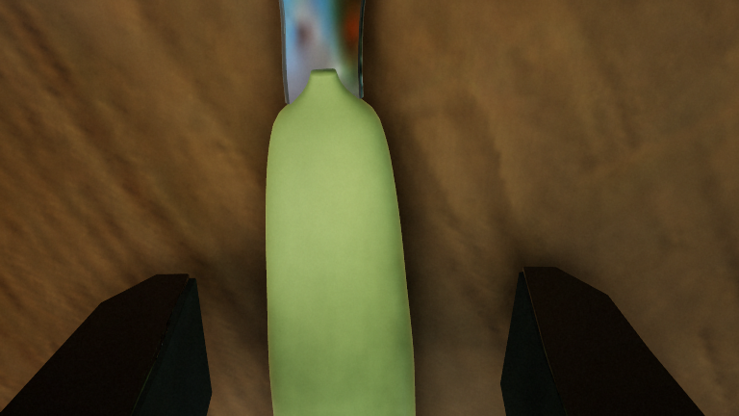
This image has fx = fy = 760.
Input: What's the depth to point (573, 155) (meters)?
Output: 0.103 m
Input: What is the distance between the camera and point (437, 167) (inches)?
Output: 4.1 in
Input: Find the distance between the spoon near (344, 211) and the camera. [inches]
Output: 3.7 in
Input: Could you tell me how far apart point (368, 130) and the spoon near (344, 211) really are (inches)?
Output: 0.4 in
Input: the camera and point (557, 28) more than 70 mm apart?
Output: yep
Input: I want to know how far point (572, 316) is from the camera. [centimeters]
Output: 9.6 cm
